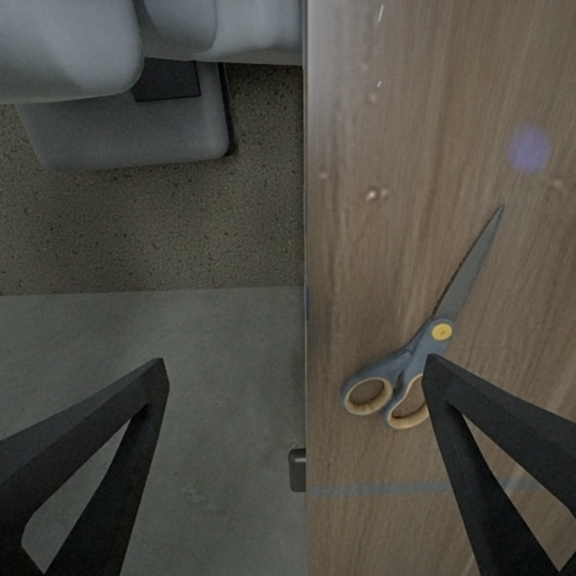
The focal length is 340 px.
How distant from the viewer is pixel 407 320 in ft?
0.82

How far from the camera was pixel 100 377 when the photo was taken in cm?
84.2

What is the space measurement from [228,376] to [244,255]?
0.46m

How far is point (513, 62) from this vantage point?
17.1 centimetres

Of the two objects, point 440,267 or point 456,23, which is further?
point 440,267

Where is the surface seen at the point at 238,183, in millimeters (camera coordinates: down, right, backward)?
(-322, -153, -1034)

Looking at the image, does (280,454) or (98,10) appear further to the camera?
(280,454)

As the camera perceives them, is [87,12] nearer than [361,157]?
No

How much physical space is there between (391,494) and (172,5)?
636 mm

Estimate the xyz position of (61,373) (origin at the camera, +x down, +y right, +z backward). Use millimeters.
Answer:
(219, -577, -857)

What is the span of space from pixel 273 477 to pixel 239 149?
846 mm

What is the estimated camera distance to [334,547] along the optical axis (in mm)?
422

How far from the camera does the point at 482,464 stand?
0.306 feet

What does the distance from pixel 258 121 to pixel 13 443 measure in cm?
101.8

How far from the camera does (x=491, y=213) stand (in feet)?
0.69

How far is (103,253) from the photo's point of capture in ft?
3.75

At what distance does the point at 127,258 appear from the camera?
1154 mm
